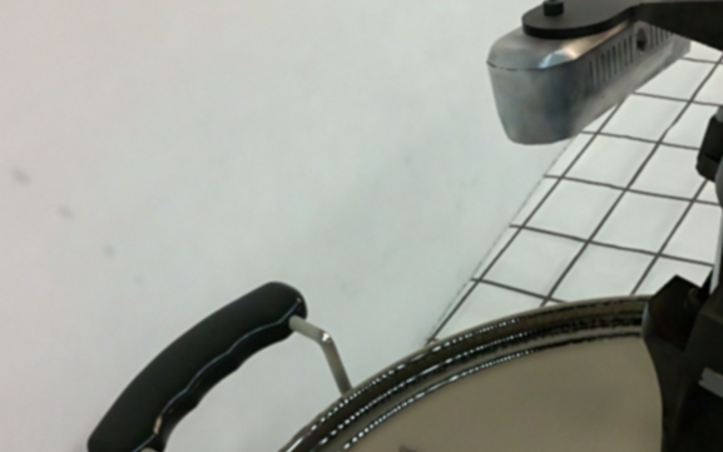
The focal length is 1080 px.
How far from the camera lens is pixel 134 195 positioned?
369 millimetres

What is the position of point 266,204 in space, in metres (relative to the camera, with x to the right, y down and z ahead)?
(-0.036, -0.008, 0.426)

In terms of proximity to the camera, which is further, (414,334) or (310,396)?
(414,334)

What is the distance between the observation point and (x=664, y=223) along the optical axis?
56.2cm

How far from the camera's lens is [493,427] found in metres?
0.350

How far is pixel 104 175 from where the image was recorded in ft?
1.173

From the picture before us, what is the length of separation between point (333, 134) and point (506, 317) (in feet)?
0.482

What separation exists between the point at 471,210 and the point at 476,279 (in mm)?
36

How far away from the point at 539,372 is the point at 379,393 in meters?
0.052

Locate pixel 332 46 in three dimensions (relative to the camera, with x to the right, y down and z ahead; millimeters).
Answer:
(-11, -72, 448)

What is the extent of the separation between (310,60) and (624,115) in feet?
0.921

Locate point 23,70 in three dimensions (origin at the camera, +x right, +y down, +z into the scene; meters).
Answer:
(-0.097, -0.045, 0.327)

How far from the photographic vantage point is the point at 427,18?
1.655 ft

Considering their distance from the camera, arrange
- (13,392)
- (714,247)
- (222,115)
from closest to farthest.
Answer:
(13,392) → (222,115) → (714,247)

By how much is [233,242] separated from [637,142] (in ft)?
0.998

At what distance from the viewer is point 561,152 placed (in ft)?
2.135

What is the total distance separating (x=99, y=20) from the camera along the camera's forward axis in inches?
13.71

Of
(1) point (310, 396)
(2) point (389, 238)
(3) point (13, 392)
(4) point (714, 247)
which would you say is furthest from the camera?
(4) point (714, 247)

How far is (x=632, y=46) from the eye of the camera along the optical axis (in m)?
0.282

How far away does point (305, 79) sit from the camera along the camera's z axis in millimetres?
436

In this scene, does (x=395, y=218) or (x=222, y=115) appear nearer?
(x=222, y=115)

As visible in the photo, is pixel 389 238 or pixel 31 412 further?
pixel 389 238

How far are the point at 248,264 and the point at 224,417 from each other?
0.060 meters
